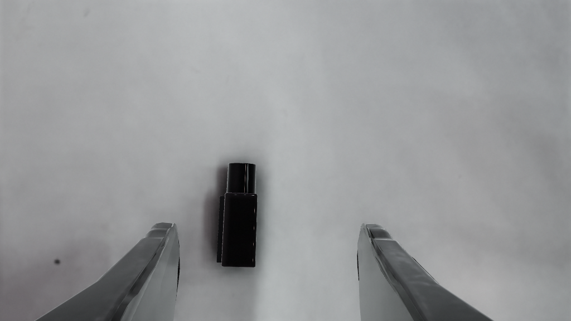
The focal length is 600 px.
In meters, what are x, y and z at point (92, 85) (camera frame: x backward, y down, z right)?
(-0.202, -0.025, -0.065)

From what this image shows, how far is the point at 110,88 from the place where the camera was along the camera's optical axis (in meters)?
0.20

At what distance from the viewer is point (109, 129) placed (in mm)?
201

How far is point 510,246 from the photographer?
8.27 inches

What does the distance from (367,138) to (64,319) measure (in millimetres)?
138

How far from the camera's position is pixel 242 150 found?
20.5 centimetres

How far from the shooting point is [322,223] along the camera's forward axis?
0.20 m

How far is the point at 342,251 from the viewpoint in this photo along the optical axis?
20.5cm

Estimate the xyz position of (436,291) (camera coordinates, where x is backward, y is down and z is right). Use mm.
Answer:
(-102, 23, 26)

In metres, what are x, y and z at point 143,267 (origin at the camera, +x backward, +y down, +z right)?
(-0.113, 0.020, -0.027)

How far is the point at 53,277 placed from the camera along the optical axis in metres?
0.20

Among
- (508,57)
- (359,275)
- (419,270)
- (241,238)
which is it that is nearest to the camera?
(419,270)

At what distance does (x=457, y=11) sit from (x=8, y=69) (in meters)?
0.16

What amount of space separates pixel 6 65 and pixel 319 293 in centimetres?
13.0

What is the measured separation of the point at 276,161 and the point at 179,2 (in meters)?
0.07

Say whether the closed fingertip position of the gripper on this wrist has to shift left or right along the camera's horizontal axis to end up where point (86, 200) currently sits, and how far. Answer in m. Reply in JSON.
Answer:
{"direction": "left", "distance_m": 0.062}

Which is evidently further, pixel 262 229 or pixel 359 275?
pixel 262 229

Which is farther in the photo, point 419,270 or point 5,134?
point 5,134

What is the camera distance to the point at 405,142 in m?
0.21

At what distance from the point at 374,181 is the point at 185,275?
72 mm

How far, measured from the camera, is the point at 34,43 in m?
0.20

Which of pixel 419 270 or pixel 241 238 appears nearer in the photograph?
pixel 419 270

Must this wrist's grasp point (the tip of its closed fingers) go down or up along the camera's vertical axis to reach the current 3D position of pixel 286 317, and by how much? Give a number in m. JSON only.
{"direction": "down", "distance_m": 0.041}

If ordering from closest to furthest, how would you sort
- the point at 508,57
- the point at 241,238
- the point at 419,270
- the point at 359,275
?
the point at 419,270
the point at 359,275
the point at 241,238
the point at 508,57

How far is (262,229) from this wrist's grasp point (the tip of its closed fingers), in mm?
62

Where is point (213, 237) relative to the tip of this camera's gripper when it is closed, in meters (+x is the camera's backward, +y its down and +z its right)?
(-0.059, 0.014, -0.020)

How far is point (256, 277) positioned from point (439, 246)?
0.212 feet
